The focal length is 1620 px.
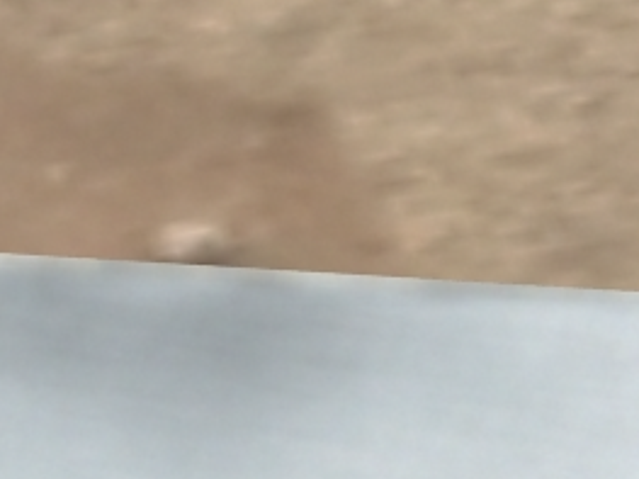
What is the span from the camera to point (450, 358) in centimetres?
15.2

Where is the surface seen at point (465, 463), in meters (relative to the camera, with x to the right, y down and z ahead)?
(0.013, 0.020, 0.147)

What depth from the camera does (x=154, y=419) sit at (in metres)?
0.15

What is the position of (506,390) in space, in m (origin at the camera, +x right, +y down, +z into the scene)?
(0.017, 0.014, 0.151)

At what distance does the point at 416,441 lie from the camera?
0.15m

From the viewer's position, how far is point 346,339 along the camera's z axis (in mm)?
153

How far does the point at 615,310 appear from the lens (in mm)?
157

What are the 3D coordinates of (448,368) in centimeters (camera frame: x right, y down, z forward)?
(1.2, 1.2, 15.2)

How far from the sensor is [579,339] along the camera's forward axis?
15.5 cm

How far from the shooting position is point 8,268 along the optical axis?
0.15m

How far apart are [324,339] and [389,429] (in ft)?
0.04

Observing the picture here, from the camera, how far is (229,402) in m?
0.15

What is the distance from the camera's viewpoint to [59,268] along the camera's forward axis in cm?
15.5
